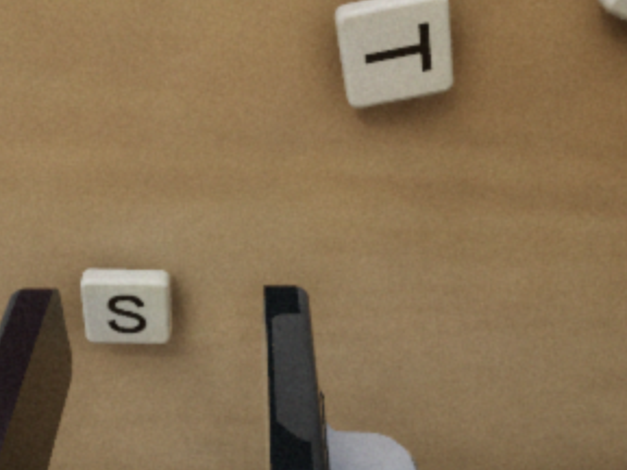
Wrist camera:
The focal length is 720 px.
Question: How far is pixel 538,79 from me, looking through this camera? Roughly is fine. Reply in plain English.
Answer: The scene depth at pixel 538,79 is 14 cm.

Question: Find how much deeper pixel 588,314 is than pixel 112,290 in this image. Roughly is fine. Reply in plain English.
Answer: From the camera, pixel 588,314 is more distant than pixel 112,290 by 2 cm.

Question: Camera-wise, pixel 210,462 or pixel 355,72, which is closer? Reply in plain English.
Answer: Of pixel 210,462 and pixel 355,72, the camera is closer to pixel 355,72.

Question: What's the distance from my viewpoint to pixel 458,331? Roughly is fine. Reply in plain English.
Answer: Pixel 458,331 appears at a camera distance of 17 cm.

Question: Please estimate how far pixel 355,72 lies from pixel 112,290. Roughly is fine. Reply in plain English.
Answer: Between pixel 355,72 and pixel 112,290, the distance is 7 cm.

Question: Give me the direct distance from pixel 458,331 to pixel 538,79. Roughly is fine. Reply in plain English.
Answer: From pixel 458,331 to pixel 538,79 it is 6 cm.

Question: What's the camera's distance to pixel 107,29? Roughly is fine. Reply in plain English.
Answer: The z-distance from the camera to pixel 107,29 is 12 cm.

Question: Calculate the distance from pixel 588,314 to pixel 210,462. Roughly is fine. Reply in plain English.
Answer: In the real scene, pixel 588,314 and pixel 210,462 are separated by 10 cm, point to point.

